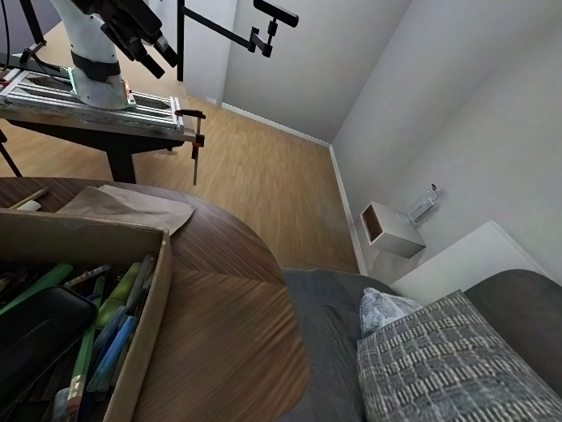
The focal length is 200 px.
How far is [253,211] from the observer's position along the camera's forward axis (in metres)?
1.830

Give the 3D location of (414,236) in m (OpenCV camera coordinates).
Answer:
(0.862, 0.174, 1.277)

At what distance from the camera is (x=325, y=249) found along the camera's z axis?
1.806 meters

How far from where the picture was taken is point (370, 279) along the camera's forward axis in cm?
113.2

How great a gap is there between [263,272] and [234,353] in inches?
5.33

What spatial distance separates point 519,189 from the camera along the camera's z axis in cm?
90.0

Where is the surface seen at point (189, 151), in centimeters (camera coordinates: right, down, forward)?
(-94.8, -60.7, 212.9)

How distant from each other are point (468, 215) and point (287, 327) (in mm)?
1262

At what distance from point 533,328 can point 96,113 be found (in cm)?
153.5

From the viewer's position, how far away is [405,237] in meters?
1.231

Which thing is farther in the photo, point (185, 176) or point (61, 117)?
point (185, 176)

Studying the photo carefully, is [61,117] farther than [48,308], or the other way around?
[61,117]

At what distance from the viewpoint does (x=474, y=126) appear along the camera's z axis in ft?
3.951

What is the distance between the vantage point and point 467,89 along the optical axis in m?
1.332

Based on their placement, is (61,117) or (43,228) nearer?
(43,228)

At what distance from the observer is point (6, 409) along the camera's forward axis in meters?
0.154

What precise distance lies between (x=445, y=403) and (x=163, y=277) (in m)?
0.677
